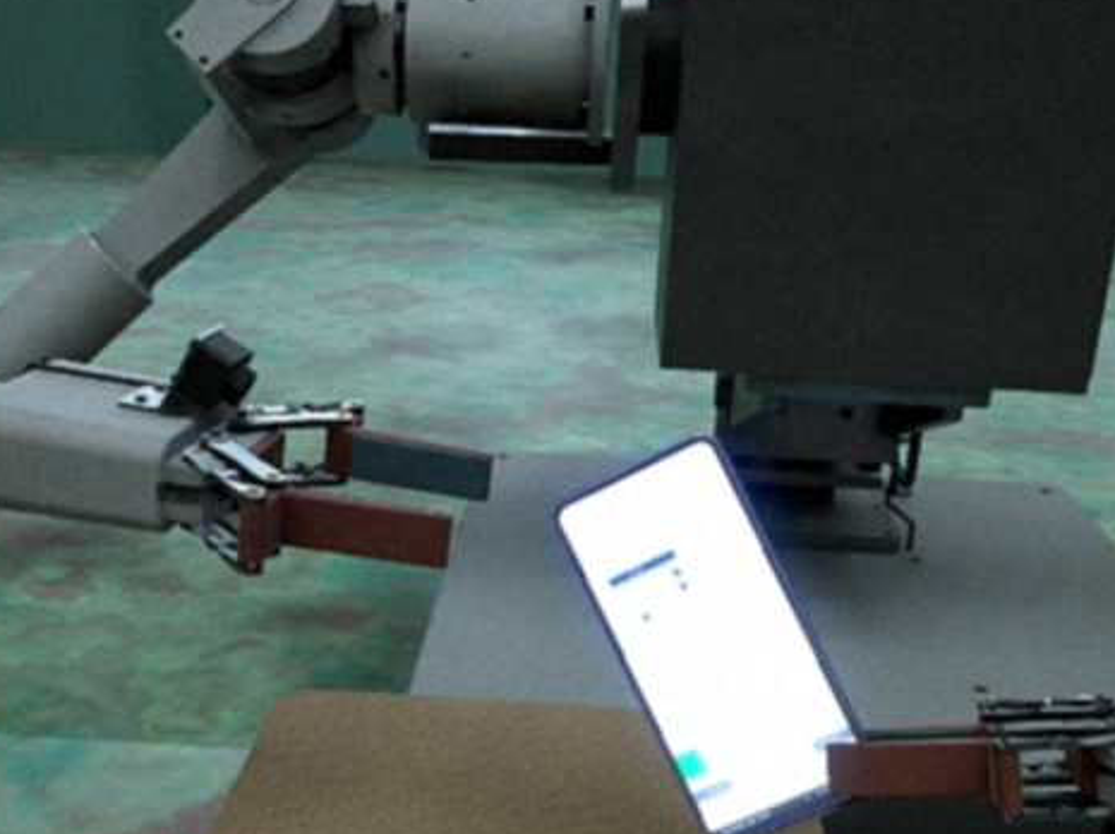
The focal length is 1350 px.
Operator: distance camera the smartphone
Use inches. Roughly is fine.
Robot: Around 22 inches.
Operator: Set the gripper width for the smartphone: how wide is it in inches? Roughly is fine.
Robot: Roughly 3 inches.
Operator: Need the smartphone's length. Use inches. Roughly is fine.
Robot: About 6 inches, I think.
